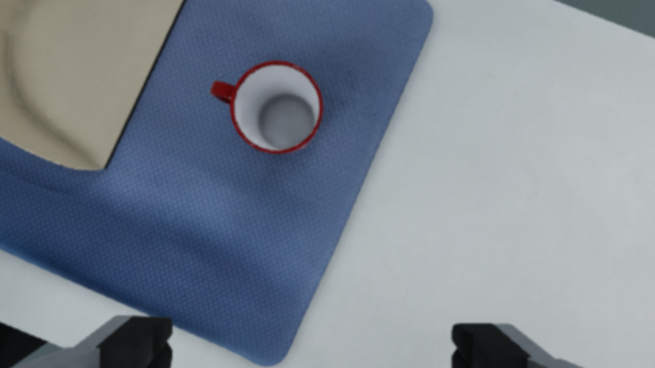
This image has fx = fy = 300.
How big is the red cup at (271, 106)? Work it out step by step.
Physical size ≈ 7.0 cm
Endpoints: (255, 65), (289, 153)
Size in the image = √((289 - 255)² + (153 - 65)²) = 94 px
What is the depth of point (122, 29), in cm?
31.3
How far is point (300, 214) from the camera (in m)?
0.315
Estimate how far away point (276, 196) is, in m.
0.315
